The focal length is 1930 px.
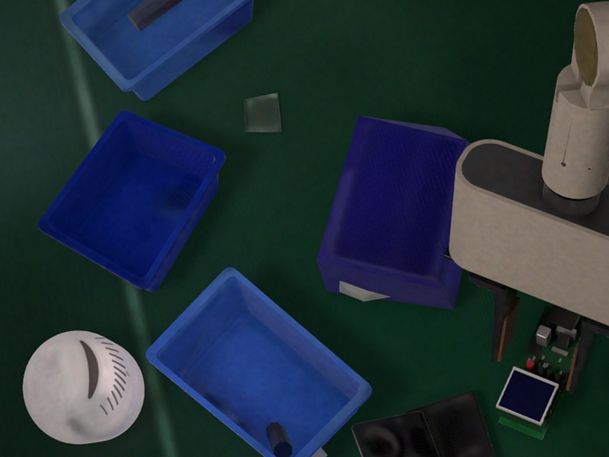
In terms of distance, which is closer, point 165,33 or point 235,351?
point 235,351

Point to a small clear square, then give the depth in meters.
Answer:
(268, 112), 1.523 meters

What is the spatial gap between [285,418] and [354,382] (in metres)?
0.07

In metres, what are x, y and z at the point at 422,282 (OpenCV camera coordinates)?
(0.085, 0.039, 1.391)

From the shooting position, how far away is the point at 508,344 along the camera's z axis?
1373 mm

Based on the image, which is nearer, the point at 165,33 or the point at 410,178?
the point at 410,178

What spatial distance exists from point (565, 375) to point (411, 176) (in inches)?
7.23

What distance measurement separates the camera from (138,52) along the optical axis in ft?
5.12

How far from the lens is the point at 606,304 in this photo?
1.26 m

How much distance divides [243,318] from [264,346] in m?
0.03

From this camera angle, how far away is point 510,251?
126.3 cm

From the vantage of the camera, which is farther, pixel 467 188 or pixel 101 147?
pixel 101 147

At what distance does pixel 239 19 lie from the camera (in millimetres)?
1543

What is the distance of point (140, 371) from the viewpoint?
141.7 centimetres

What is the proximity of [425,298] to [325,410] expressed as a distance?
0.11 metres

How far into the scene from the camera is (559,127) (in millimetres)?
1171

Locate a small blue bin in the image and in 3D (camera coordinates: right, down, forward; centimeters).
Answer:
(106, 221), at (-15.4, -0.5, 150.4)

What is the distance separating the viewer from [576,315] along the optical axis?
4.572ft

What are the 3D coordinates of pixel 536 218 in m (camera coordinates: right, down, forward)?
(0.147, -0.006, 1.229)
